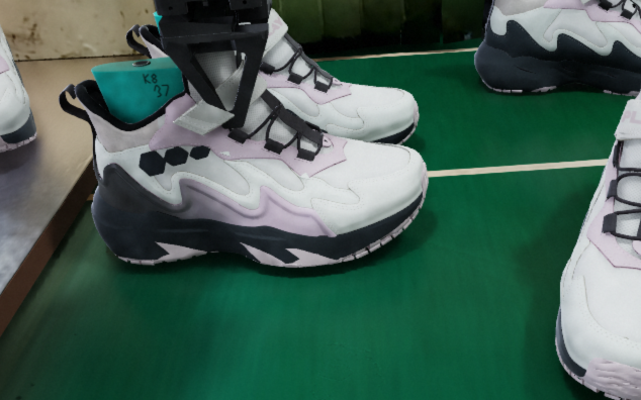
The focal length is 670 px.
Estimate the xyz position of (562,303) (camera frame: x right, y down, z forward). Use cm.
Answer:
(14.4, 6.2, 39.4)

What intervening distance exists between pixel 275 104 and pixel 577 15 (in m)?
0.384

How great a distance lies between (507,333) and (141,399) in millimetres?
235

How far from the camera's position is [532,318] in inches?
17.54

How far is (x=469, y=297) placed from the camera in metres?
0.468

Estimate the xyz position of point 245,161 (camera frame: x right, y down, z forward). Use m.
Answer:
(-0.054, -0.028, 0.480)

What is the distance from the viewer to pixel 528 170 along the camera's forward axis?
605 mm

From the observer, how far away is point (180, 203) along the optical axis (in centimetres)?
48.9

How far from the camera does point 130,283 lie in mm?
510

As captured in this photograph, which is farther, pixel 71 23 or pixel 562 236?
pixel 71 23

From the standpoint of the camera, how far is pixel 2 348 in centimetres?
46.1

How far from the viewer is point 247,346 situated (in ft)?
1.458

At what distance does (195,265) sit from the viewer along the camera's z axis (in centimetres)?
52.3

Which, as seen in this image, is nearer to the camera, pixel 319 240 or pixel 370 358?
pixel 370 358

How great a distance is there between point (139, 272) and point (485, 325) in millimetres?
263

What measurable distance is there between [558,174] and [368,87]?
194 mm

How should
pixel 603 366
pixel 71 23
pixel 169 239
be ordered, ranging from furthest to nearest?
pixel 71 23 → pixel 169 239 → pixel 603 366

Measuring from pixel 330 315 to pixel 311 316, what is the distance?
0.041 ft

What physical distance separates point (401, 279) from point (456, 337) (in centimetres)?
6.9

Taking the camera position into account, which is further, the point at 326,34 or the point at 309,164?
the point at 326,34

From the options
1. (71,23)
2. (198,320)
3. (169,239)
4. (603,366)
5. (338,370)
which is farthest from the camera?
(71,23)

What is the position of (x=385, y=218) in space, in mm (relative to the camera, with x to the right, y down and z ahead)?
(48, 14, 490)

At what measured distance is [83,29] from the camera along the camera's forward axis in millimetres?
840
